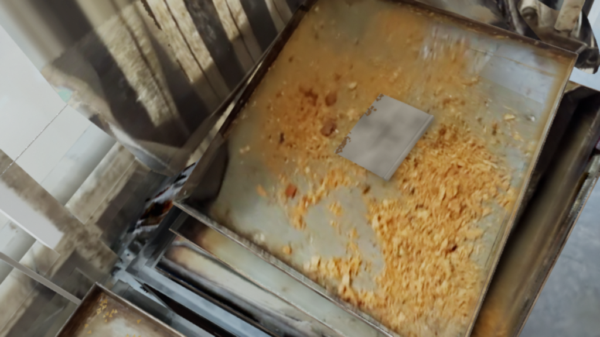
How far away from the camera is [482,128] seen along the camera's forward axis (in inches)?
30.46

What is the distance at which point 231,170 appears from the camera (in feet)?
2.689

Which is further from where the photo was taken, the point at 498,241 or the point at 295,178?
the point at 295,178

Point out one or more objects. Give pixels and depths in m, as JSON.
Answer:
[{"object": "crumb tray", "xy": [304, 210], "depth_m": 0.766}, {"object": "grey scraper", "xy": [384, 155], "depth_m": 0.776}]

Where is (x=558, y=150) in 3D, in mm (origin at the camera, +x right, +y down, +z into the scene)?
(337, -23, 758)

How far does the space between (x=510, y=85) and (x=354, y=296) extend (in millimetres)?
365

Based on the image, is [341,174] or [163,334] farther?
[341,174]

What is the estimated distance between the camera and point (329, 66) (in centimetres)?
87.6

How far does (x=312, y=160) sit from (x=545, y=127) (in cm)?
30.8

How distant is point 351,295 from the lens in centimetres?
69.8

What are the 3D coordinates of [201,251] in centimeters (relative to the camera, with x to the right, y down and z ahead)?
(-15.3, 12.9, 90.4)

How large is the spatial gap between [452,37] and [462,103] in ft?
0.390

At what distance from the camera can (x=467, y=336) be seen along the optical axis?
629 mm

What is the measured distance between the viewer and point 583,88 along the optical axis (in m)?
0.777

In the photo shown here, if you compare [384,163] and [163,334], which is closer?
[163,334]

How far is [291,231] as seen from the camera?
2.478 ft

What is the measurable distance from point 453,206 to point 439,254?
6.7 cm

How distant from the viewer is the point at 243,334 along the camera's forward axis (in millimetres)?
706
